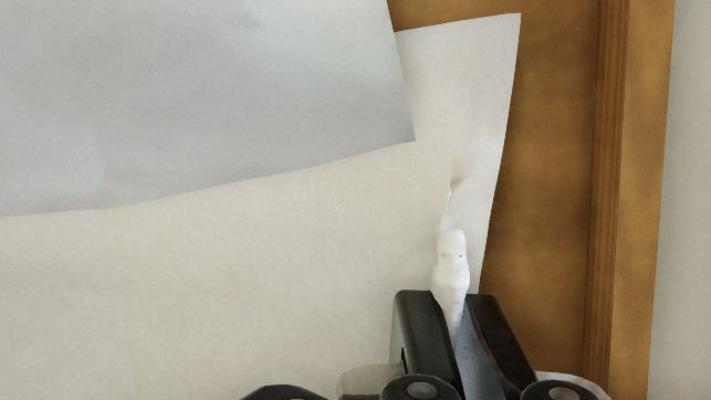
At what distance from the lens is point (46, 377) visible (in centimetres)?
18.0

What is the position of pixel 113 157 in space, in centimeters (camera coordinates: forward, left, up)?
(16.5, 4.6, 0.8)

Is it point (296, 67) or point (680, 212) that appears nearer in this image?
point (296, 67)

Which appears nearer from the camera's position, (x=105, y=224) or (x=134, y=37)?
(x=134, y=37)

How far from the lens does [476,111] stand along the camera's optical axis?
6.55 inches

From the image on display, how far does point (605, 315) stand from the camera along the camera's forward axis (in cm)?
17.3

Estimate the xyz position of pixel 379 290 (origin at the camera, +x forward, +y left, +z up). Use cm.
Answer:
(17.2, -0.5, -1.8)

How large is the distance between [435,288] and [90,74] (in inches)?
2.90

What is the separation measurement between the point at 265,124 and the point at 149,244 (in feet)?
0.114

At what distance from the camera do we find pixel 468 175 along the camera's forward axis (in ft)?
0.541

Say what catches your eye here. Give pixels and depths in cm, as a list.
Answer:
- wooden tray wall (612, 204): 16.6 cm

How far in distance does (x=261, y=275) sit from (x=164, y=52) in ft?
0.158

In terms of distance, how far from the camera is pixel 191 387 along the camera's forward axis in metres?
0.180

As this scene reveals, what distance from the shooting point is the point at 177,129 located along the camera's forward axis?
16.2 centimetres

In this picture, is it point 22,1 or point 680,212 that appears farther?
point 680,212

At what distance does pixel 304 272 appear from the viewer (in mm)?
171

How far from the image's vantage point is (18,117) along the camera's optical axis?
159 millimetres

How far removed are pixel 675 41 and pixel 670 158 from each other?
0.025 m
